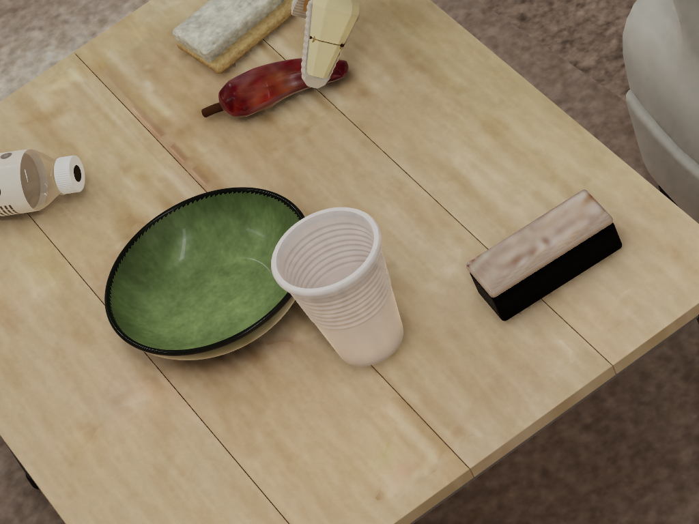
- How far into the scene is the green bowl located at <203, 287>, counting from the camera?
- 262 cm.
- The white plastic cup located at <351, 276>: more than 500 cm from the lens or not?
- No.
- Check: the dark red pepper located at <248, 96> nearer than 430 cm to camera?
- Yes.
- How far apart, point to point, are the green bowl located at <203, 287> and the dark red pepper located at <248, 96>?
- 24 cm.
